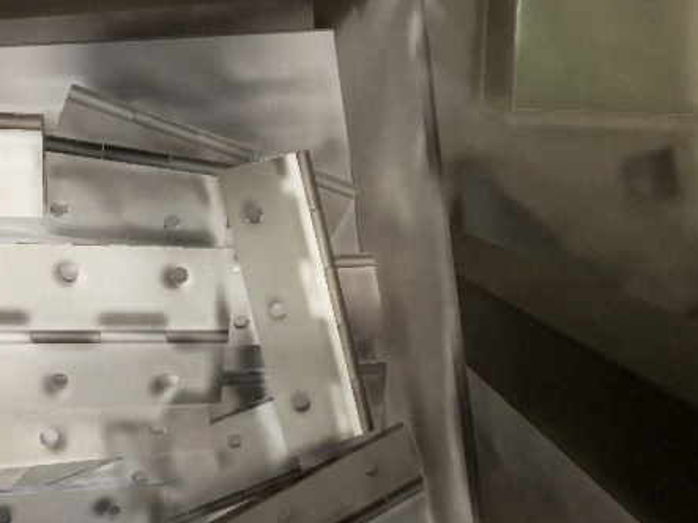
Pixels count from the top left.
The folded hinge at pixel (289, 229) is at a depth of 18.9 centimetres.
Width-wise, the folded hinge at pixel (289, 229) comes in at 2.2 centimetres.
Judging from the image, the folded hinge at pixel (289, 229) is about 7.0 centimetres long.
